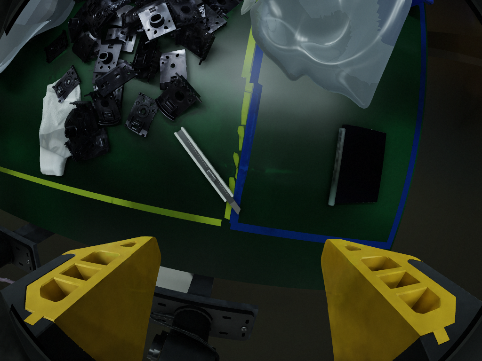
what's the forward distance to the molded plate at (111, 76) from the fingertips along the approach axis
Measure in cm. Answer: It's 22.3 cm.
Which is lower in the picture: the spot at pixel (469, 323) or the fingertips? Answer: In the picture, the spot at pixel (469, 323) appears lower than the fingertips.
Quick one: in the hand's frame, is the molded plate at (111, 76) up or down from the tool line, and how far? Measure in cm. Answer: For the arm to point straight at the molded plate at (111, 76), its up/down shift in the gripper frame is 6.3 cm up.
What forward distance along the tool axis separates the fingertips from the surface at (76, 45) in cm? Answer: About 26.8 cm along the axis.
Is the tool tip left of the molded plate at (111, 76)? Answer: No
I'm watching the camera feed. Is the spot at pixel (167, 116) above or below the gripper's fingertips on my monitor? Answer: The spot at pixel (167, 116) appears above the gripper's fingertips in the picture.
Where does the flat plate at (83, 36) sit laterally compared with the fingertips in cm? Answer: About 25.0 cm to the left.
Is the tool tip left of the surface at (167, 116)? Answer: No
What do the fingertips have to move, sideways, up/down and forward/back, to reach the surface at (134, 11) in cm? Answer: That's 15.5 cm to the left, 15.6 cm up and 26.4 cm forward.
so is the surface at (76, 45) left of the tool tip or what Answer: Yes
